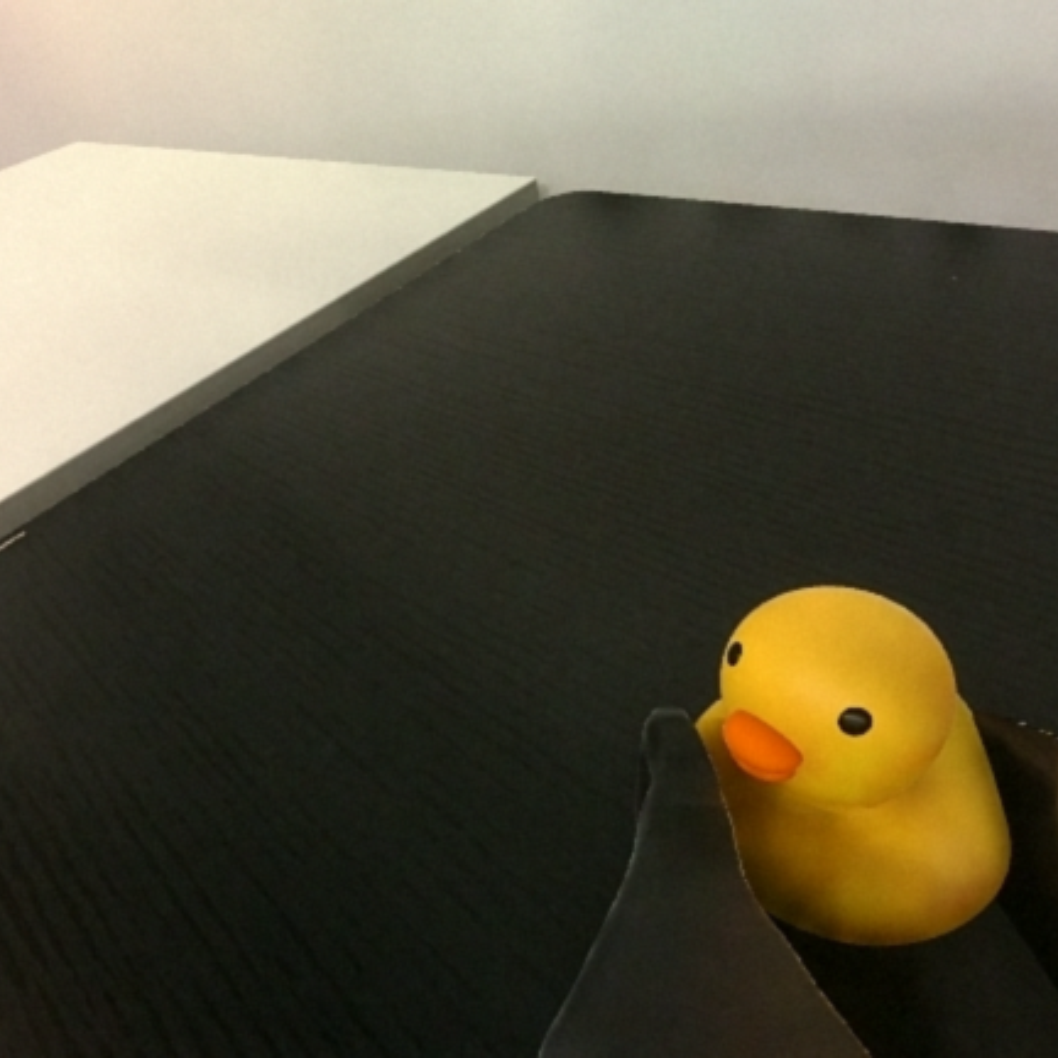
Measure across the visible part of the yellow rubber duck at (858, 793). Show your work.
True span ≈ 4.4 cm
Endpoints: (793, 591), (906, 942)
Apparent span = √((906 - 793)² + (942 - 591)²) = 369 px
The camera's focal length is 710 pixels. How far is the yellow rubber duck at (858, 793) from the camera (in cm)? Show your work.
Distance from the camera = focal length · true span / apparent span = 710 · 4.4 / 369 = 8.5 cm
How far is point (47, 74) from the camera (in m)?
0.78
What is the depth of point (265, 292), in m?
0.37
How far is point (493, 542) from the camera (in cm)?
21.4
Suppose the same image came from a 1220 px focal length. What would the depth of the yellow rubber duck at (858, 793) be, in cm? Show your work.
Distance from the camera = focal length · true span / apparent span = 1220 · 4.4 / 369 = 14.5 cm
